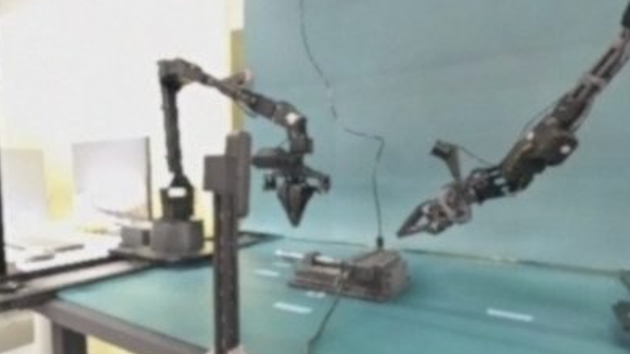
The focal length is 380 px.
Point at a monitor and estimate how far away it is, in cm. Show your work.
Location: (109, 175)
Edge pixels: (110, 139), (113, 222)
Size in pixels = sqrt((113 - 110)^2 + (222 - 139)^2) = 83 px
True size: about 32.1 cm
Distance from the camera = focal length * true size / size in pixels = 380 * 32.1 / 83 = 147.0 cm
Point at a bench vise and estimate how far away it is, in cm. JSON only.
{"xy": [325, 276], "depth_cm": 70.5}
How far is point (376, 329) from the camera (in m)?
0.520
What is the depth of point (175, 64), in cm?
84.2
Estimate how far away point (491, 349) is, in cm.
45.9
